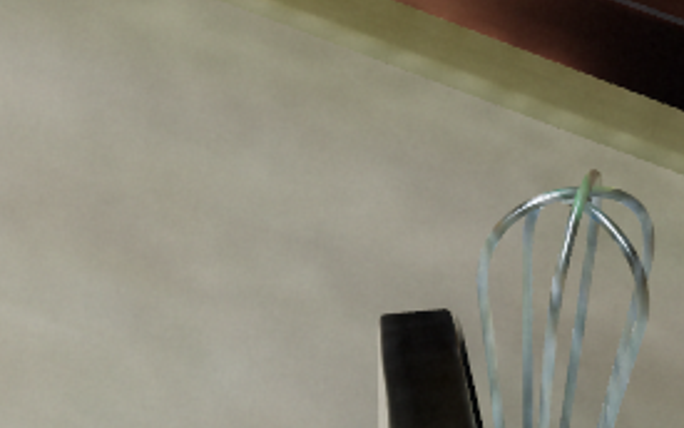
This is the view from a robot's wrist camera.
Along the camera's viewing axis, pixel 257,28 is 0.24 meters out.
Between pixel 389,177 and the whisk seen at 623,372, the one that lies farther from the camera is pixel 389,177.
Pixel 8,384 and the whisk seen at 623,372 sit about 0.11 meters from each other.
